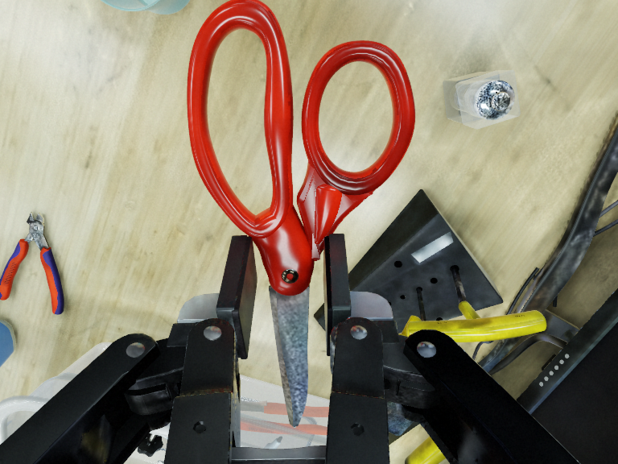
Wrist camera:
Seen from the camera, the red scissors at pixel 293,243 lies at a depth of 0.142 m.
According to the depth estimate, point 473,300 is 0.434 m from the camera.
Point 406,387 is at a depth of 0.105 m.
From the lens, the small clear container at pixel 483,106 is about 0.325 m away.
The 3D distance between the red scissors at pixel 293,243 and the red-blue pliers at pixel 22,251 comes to 0.456 m.
